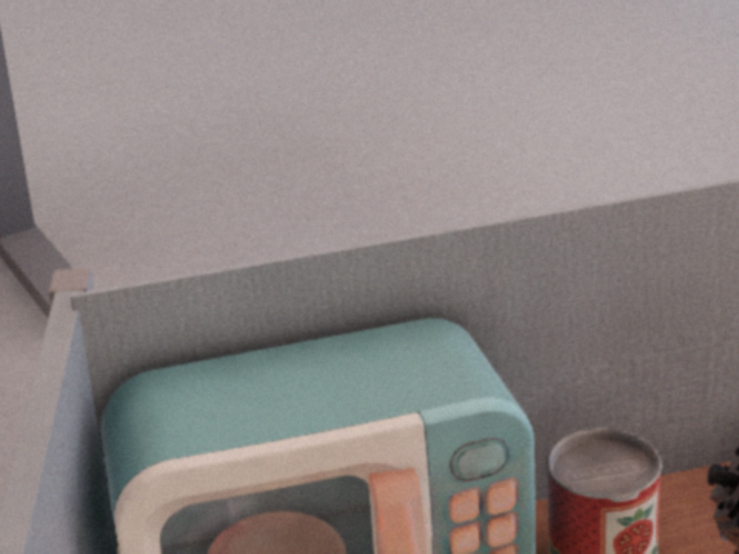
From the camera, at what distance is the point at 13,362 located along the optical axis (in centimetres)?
254.3

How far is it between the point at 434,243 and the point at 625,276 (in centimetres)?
12.6

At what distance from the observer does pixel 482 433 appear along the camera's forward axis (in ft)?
3.117

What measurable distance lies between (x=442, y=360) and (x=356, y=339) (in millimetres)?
55

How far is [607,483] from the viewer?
1.007 metres

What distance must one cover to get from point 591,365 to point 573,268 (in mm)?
73

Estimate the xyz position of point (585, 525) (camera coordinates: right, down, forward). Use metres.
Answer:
(0.123, 0.141, 0.999)

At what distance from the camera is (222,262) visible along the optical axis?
275.9 centimetres

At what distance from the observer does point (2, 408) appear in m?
2.443

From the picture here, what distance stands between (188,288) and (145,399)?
6.8 cm

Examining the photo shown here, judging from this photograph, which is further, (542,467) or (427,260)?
(542,467)

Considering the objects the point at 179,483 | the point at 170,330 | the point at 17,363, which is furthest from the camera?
the point at 17,363

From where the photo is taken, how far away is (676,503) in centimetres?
110.6

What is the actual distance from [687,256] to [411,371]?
200mm

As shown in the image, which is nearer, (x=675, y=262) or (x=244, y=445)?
(x=244, y=445)

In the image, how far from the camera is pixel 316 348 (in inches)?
39.47

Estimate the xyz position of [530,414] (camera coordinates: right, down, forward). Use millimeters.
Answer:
(100, 85, 1093)

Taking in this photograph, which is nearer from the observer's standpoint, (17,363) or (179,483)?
(179,483)

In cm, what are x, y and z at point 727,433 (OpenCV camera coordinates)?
(23.1, 10.1, 114.0)

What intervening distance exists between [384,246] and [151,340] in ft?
0.469

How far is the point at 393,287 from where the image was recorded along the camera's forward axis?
1022mm

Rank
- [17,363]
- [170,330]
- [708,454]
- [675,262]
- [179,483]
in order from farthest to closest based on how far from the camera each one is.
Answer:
[17,363], [708,454], [675,262], [170,330], [179,483]

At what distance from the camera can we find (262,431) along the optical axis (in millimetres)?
936
